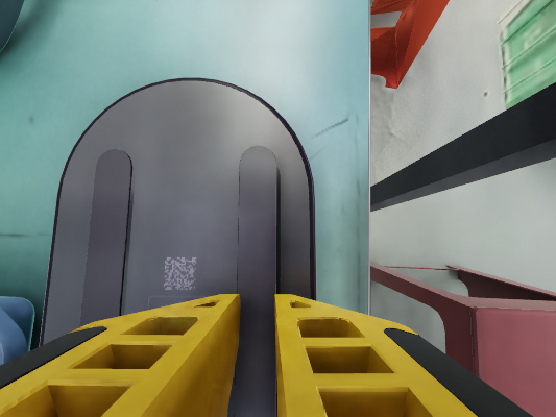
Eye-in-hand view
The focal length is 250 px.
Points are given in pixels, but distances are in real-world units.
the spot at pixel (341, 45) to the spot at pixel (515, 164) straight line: 8.9 inches.
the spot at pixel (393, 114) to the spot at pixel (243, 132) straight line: 39.3 inches.
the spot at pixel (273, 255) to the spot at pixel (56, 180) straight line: 4.8 inches.
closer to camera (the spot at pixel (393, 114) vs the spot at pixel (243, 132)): The spot at pixel (243, 132).
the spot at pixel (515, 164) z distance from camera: 9.3 inches.
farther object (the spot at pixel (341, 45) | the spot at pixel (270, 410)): The spot at pixel (341, 45).
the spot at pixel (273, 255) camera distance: 3.1 inches.
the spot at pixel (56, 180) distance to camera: 4.8 inches.
